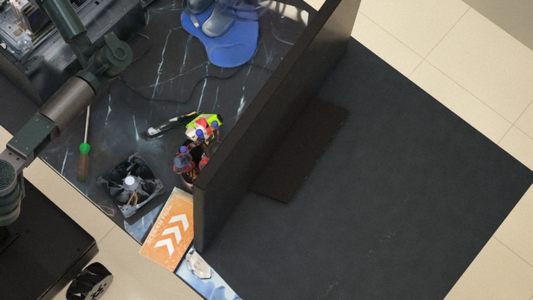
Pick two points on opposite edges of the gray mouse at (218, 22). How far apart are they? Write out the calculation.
True size ≈ 6.4 cm
Opposite edges: (210, 15), (227, 29)
Size in the image = sqrt((227 - 210)^2 + (29 - 15)^2) = 22 px
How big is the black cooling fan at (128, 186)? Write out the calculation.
True size ≈ 12.8 cm
Opposite edges: (111, 199), (152, 170)
Size in the image = sqrt((152 - 111)^2 + (199 - 170)^2) = 50 px
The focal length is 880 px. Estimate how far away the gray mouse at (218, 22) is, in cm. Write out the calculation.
Distance = focal length * true size / size in the image = 880 * 6.4 / 22 = 256.0 cm
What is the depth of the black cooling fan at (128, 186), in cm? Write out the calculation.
Distance = focal length * true size / size in the image = 880 * 12.8 / 50 = 225.3 cm
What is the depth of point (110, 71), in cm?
182.0
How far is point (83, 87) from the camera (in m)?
1.783
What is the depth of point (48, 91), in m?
2.232
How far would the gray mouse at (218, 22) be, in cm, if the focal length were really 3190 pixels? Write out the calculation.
Distance = focal length * true size / size in the image = 3190 * 6.4 / 22 = 928.0 cm
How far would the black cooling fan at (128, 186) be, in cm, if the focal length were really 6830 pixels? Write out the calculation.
Distance = focal length * true size / size in the image = 6830 * 12.8 / 50 = 1748.5 cm
